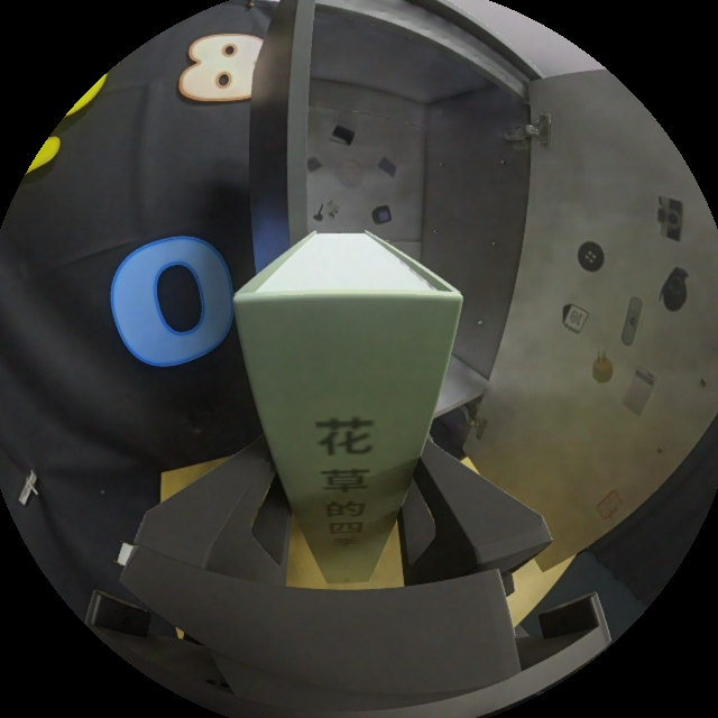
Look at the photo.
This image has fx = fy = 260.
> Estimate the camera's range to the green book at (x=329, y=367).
About 4.9 centimetres.
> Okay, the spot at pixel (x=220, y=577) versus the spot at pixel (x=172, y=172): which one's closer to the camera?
The spot at pixel (x=220, y=577) is in front.
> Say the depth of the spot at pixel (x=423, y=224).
55.7 centimetres.
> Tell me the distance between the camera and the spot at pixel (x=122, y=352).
Around 46.2 centimetres.
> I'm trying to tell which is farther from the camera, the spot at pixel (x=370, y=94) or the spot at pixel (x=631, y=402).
The spot at pixel (x=370, y=94), by depth.
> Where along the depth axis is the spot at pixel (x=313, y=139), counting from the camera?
Looks like 36.6 centimetres.
